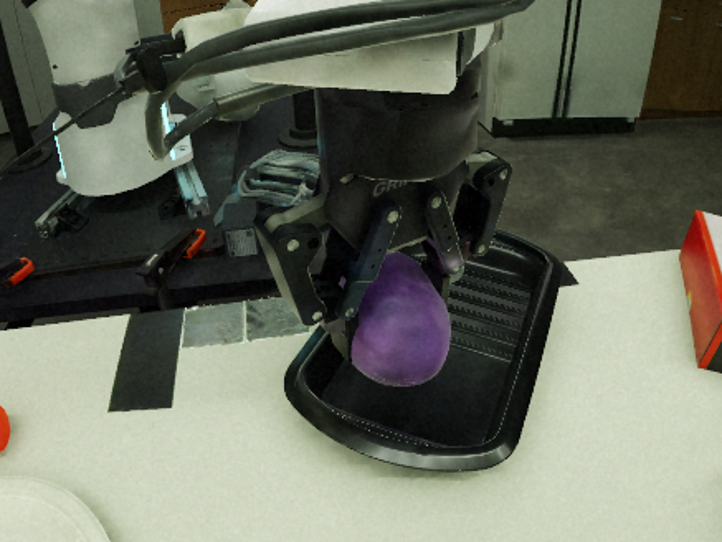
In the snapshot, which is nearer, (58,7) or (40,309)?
(58,7)

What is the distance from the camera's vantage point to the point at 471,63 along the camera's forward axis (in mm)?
206

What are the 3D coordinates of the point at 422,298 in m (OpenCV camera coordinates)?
(0.034, 0.015, 0.296)

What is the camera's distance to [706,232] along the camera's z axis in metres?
0.421

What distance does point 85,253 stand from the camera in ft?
1.827

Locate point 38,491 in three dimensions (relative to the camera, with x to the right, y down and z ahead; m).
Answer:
(-0.200, 0.134, 0.273)

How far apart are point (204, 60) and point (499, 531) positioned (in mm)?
281

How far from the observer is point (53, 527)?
0.269 m

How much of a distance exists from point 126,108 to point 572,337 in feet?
1.688

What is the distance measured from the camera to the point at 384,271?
30.3 centimetres

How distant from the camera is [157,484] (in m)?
0.304

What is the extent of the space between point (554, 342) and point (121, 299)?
16.50 inches

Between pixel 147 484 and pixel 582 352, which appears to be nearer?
pixel 147 484

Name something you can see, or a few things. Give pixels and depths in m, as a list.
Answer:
- purple rounded toy (390,341): 0.281 m

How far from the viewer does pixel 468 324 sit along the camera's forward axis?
0.411 m

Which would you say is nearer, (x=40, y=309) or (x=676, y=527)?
(x=676, y=527)

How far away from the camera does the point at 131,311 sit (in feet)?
5.184

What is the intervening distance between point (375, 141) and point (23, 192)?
2.402 feet
